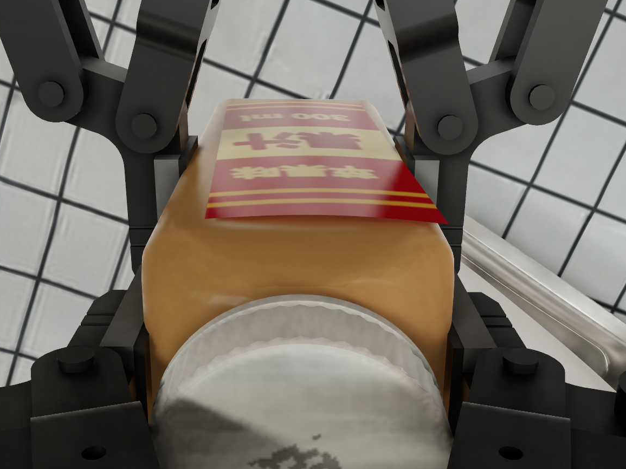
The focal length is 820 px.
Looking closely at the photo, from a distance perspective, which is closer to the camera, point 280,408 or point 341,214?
point 280,408

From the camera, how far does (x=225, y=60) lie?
0.41 m

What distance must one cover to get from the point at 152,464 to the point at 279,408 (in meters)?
0.02

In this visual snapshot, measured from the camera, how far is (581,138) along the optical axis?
1.402ft

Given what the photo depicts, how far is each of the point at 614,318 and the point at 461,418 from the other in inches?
14.74

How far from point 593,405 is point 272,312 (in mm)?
47

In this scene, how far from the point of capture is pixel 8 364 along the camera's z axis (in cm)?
45.8

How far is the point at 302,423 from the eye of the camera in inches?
4.06

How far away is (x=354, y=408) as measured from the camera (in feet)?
0.34

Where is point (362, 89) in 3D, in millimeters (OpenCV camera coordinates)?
(25, -74, 414)

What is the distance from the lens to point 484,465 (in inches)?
3.27

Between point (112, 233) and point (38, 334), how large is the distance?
2.93 inches

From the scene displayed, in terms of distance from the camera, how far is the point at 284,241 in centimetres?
12.4

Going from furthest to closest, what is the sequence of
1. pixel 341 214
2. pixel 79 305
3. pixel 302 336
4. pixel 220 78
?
pixel 79 305 > pixel 220 78 > pixel 341 214 > pixel 302 336

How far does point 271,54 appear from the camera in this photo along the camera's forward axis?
407mm

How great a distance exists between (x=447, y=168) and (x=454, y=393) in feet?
0.21

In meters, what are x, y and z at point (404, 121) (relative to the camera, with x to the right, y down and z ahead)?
(0.047, -0.058, 0.420)

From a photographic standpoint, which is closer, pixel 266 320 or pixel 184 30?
pixel 266 320

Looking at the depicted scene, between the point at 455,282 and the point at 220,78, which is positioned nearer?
the point at 455,282

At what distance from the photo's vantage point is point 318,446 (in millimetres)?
104

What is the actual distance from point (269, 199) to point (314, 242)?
0.02 m

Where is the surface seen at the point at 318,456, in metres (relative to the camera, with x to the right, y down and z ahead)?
(0.001, 0.028, 0.105)

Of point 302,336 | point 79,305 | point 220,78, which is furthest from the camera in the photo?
point 79,305
